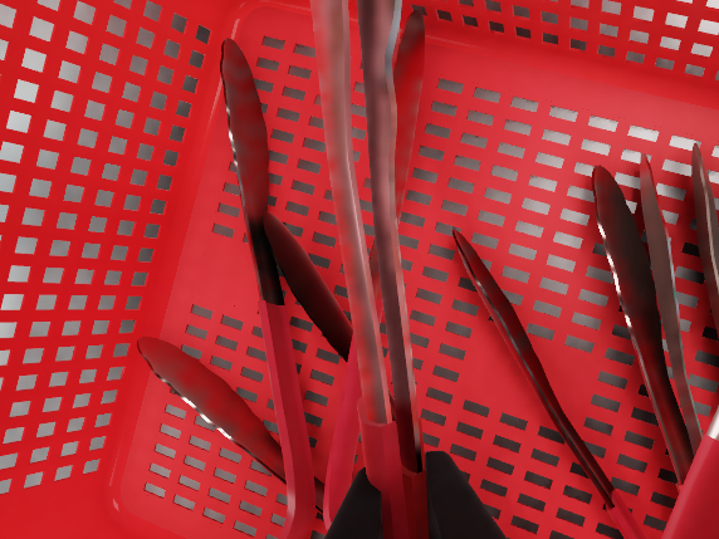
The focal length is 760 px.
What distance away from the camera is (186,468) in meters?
0.36

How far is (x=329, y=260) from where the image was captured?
0.34 meters

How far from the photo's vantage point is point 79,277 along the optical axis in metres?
0.39

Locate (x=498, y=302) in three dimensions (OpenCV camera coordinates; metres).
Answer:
(0.057, 0.013, 0.309)

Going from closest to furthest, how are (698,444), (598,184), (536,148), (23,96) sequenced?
(698,444) → (598,184) → (536,148) → (23,96)

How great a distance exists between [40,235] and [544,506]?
0.23 m

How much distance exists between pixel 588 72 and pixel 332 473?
186mm

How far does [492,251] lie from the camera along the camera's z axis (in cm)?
31.7

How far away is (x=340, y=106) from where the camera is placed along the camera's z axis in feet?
0.33

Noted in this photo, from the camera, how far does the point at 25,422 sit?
1.070 feet

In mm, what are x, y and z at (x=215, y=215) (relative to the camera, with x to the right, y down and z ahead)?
(-67, -25, 359)

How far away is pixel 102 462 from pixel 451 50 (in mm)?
249

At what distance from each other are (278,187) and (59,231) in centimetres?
9.3

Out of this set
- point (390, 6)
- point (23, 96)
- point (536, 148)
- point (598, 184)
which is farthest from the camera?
point (23, 96)

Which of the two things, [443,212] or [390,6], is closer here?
[390,6]

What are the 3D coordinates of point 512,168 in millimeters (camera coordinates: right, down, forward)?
(64, -42, 314)

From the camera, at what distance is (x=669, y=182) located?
11.56 inches

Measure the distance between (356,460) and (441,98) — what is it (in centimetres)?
16.3

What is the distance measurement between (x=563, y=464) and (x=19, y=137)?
24.4cm

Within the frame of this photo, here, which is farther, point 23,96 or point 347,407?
point 23,96

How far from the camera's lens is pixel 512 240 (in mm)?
314

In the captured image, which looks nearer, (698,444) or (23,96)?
(698,444)

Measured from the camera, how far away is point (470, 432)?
324 millimetres
